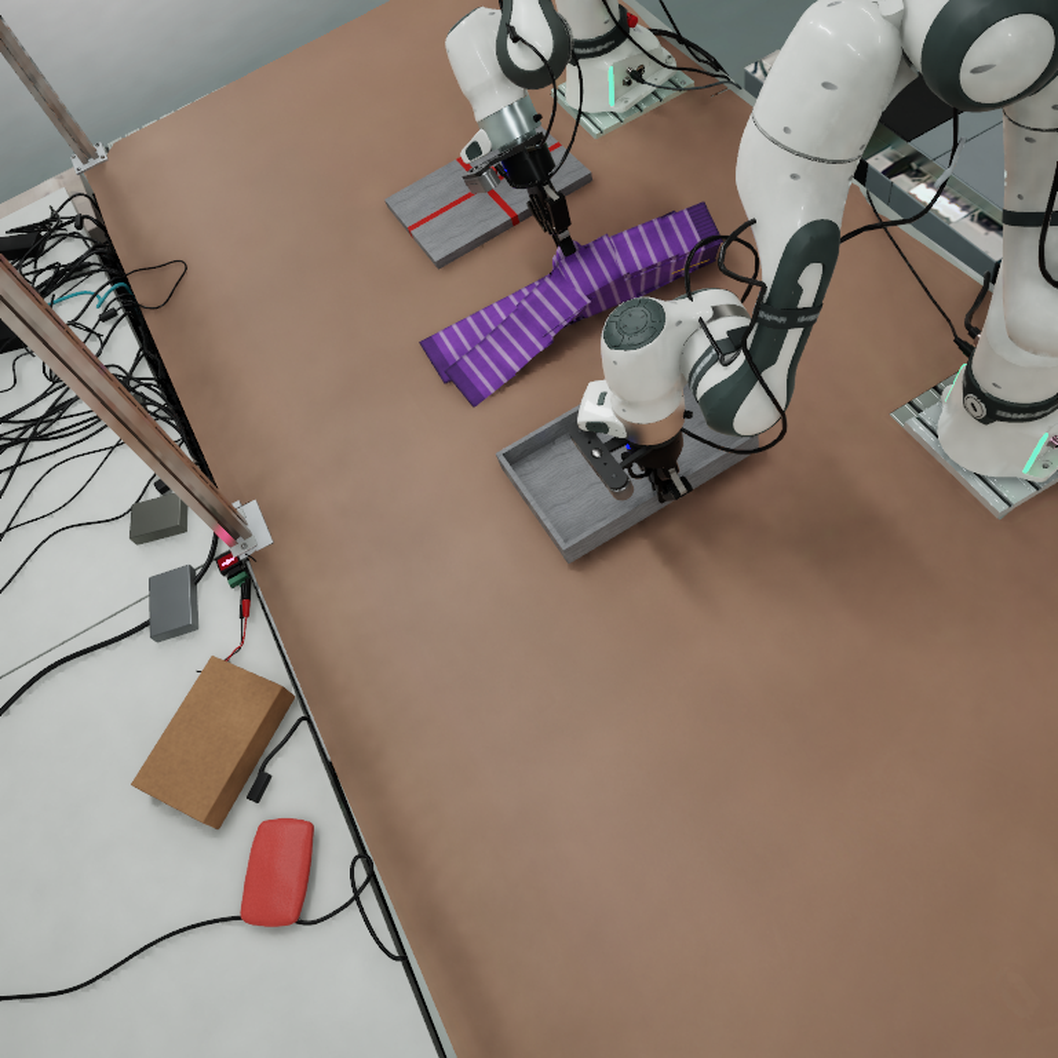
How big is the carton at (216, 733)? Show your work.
Actual size ≈ 20.1 cm
Opposite edges: (174, 808), (252, 672)
Size in pixels = √((252 − 174)² + (808 − 672)²) = 157 px
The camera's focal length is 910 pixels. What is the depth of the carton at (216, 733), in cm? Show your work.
Depth = focal length × actual size / size in pixels = 910 × 20.1 / 157 = 116.5 cm
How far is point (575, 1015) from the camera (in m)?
1.01
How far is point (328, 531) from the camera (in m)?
1.42
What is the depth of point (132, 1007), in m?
1.12
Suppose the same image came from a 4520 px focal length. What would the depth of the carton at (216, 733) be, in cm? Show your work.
Depth = focal length × actual size / size in pixels = 4520 × 20.1 / 157 = 578.7 cm
